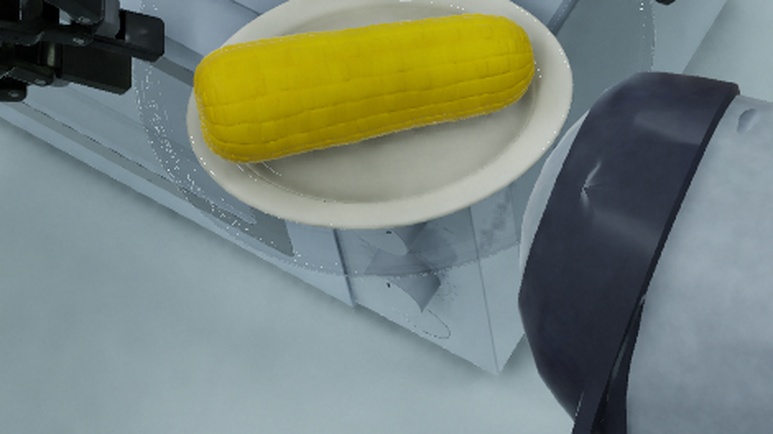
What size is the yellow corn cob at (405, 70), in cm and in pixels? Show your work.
True size ~ 15.7 cm
Edges: (199, 112), (530, 46)
Size in the image = sqrt((530 - 199)**2 + (112 - 46)**2) = 338 px
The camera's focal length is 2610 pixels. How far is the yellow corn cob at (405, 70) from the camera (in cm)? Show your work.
Depth = focal length * true size / size in the image = 2610 * 15.7 / 338 = 121.2 cm
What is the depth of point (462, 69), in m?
1.203
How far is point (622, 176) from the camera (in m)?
0.752
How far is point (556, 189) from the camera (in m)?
0.765
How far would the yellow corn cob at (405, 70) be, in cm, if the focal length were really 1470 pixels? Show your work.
Depth = focal length * true size / size in the image = 1470 * 15.7 / 338 = 68.3 cm
